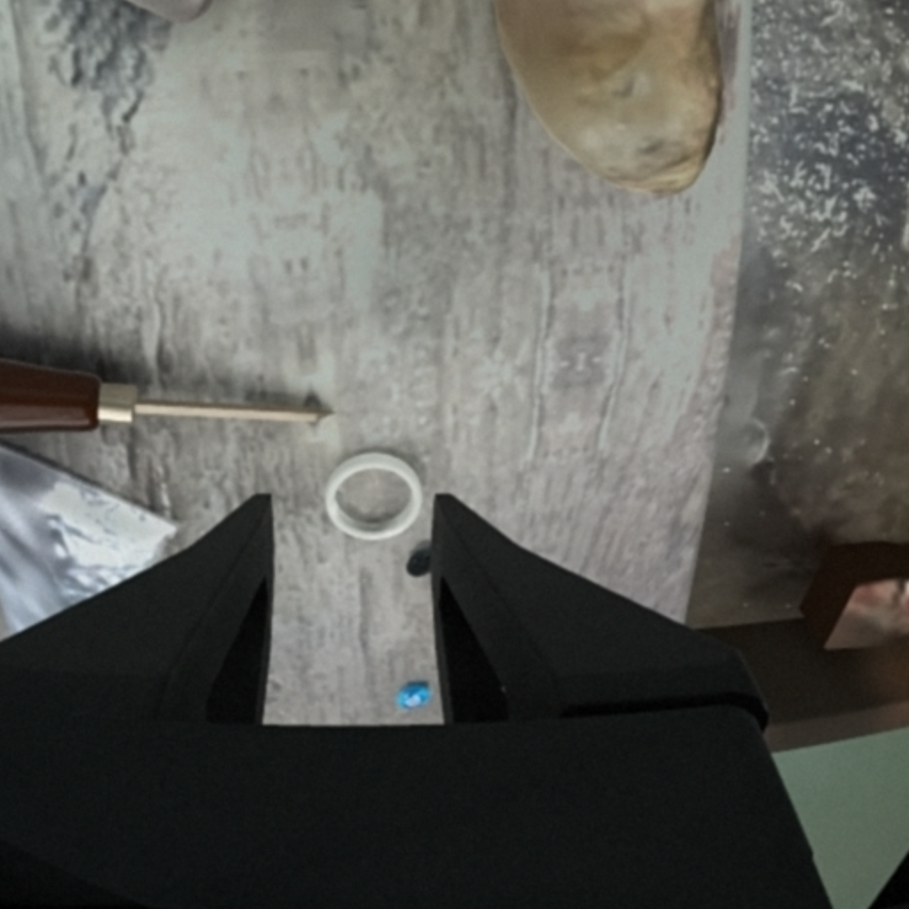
Sideways distance, fingertips to the dark brown box at (906,588)?
Answer: Right by 8.9 inches
What is the distance that the fingertips are from the white ring at (339,519)?
Answer: Approximately 2.0 inches
So is the point at (888,148) left of the fingers, or right of them?
Answer: Right
For pointing straight at the dark brown box at (906,588), is the needed shift up or down in the camera frame?
Answer: Down
gripper pushed 8 inches where it points... still short of the dark brown box at (906,588)?
Answer: No
For the gripper to line up with the point at (888,148), what vertical move in the tool frame is needed?
Answer: Up by 1.6 inches
